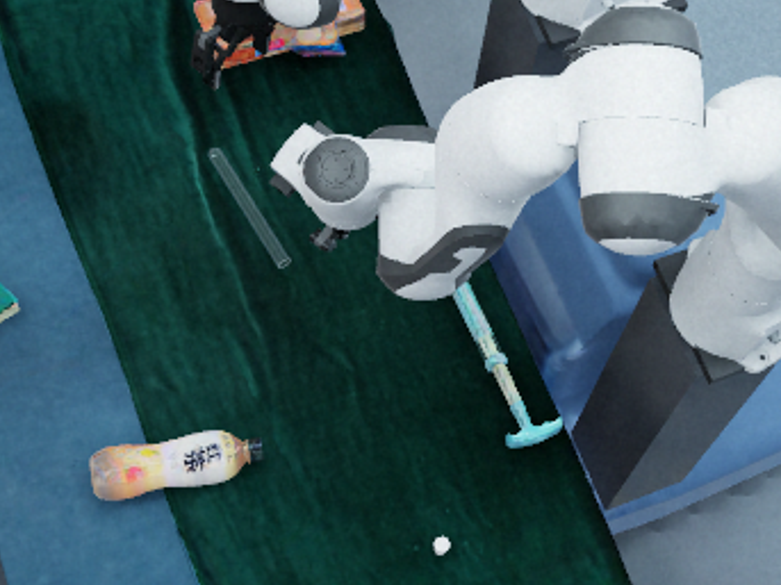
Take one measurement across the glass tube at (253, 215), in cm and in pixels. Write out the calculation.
Actual span ~ 19.4 cm
Edge pixels: (211, 147), (285, 265)
Span in pixels = sqrt((285 - 211)**2 + (265 - 147)**2) = 139 px
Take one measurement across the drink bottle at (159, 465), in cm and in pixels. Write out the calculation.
Actual span ~ 18.6 cm
Edge pixels: (91, 477), (247, 451)
Span in pixels = sqrt((247 - 91)**2 + (477 - 451)**2) = 158 px
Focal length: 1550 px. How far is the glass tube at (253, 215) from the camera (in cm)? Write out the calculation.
Depth = focal length * actual span / span in pixels = 1550 * 19.4 / 139 = 216.3 cm
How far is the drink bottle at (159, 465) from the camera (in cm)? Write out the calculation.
Depth = focal length * actual span / span in pixels = 1550 * 18.6 / 158 = 182.5 cm
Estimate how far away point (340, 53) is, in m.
2.151
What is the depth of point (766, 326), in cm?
182.7
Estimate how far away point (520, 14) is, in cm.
208.1
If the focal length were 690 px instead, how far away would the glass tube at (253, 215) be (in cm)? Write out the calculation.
Depth = focal length * actual span / span in pixels = 690 * 19.4 / 139 = 96.3 cm
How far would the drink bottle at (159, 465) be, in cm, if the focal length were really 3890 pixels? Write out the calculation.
Depth = focal length * actual span / span in pixels = 3890 * 18.6 / 158 = 457.9 cm
